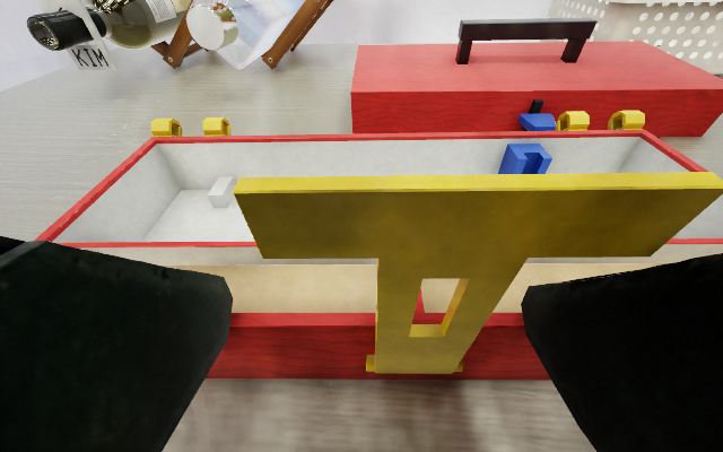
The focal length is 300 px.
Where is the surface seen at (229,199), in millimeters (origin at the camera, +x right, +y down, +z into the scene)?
(-89, -18, 203)

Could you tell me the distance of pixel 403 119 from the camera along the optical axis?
266 millimetres

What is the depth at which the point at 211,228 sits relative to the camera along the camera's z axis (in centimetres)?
18.5

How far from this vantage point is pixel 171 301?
0.06 metres

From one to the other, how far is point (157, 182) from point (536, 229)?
216 millimetres

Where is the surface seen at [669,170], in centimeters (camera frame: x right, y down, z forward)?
(17.1, -3.1, 16.5)

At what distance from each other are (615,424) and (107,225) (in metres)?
0.21

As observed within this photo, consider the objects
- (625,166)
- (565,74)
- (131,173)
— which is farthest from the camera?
(565,74)

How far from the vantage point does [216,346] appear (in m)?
0.08

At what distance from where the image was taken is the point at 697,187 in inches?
1.68

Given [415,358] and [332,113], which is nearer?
[415,358]

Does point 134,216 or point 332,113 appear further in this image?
point 332,113

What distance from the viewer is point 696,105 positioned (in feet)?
0.81

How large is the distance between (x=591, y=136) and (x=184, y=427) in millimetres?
256

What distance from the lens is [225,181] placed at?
203 mm

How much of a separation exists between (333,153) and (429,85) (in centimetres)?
12.4

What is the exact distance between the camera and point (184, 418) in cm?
11.5
